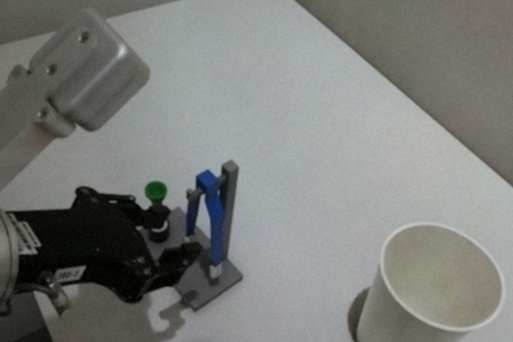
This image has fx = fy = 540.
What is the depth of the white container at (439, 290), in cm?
43.1
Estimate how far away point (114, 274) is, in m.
0.35
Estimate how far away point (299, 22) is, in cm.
78.0
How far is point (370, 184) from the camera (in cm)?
58.3
